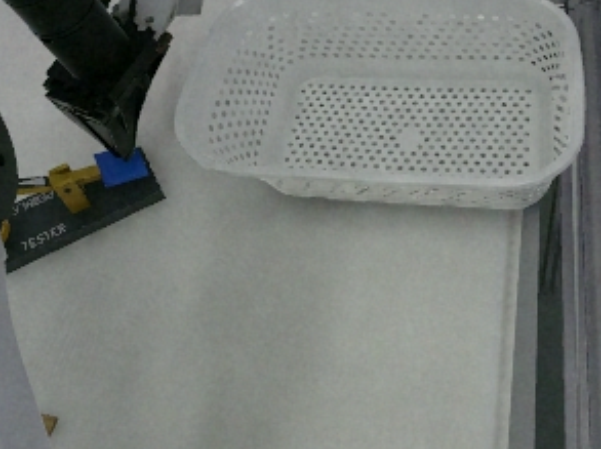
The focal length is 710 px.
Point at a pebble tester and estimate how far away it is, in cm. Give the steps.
Pixel: (58, 199)
Edges: (54, 168), (86, 235)
Size in the image = √((86 - 54)² + (235 - 168)²) = 74 px
Actual size ≈ 6.9 cm
Depth = focal length × actual size / size in the image = 710 × 6.9 / 74 = 66.2 cm
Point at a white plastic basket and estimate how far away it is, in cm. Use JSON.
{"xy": [321, 66], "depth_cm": 75.7}
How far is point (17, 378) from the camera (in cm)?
33.6
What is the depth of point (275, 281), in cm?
62.2
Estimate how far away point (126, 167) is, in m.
0.673
